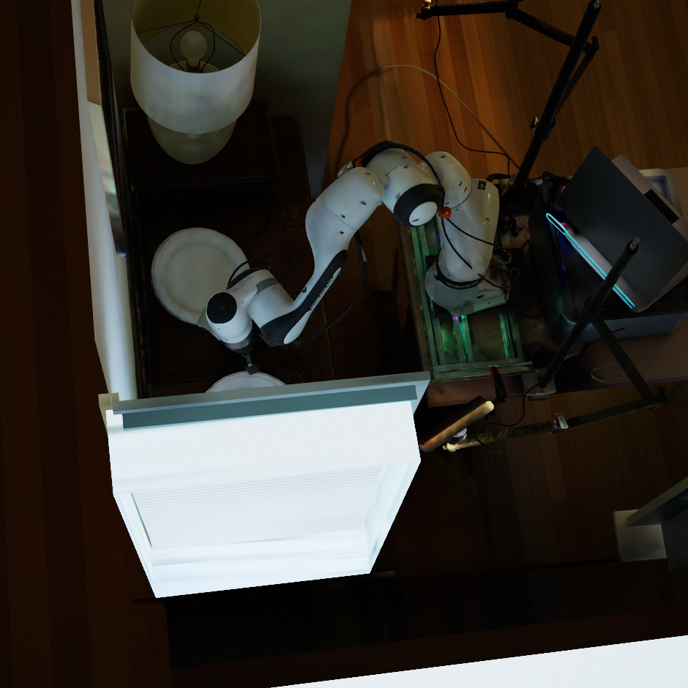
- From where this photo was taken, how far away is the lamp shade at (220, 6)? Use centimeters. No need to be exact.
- 307 cm
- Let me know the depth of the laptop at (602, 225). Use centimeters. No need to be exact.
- 324 cm
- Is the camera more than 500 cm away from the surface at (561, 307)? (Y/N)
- N
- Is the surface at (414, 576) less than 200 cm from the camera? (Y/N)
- N
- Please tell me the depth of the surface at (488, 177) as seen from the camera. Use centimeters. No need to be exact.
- 356 cm
